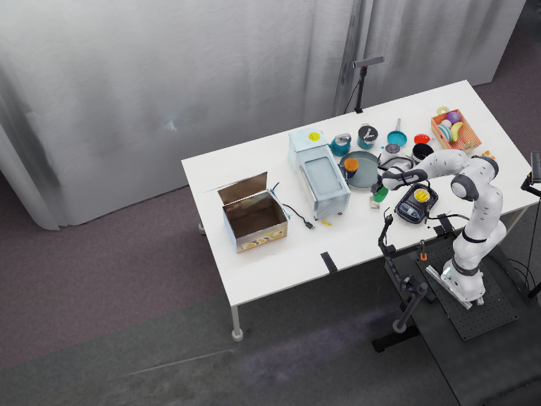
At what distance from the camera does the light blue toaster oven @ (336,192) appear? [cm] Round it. 282 centimetres.
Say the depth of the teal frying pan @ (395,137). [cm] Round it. 326 centimetres.
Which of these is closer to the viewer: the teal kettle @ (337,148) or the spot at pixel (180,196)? The teal kettle @ (337,148).
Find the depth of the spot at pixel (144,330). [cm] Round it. 345 centimetres.
